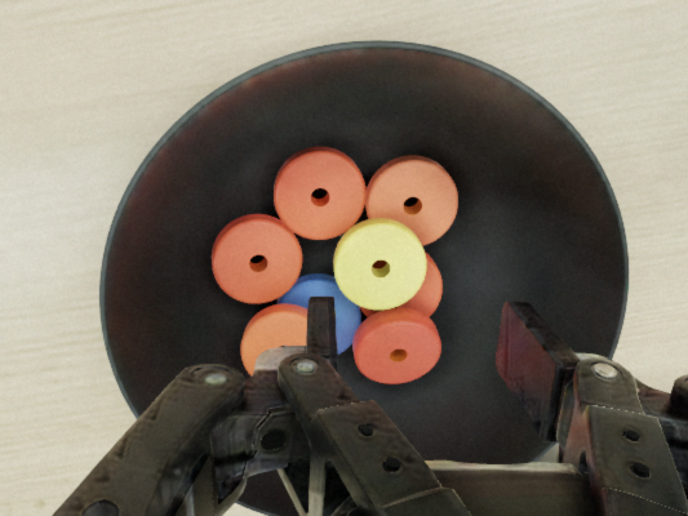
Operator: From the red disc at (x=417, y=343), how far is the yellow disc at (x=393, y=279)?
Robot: 3.1 cm.
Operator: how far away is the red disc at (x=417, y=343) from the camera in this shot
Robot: 24.2 cm.
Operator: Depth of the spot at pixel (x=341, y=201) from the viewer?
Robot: 23.0 cm.
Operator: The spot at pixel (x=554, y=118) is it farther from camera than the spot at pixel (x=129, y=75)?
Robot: No.
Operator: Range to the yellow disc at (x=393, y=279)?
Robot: 23.2 cm.
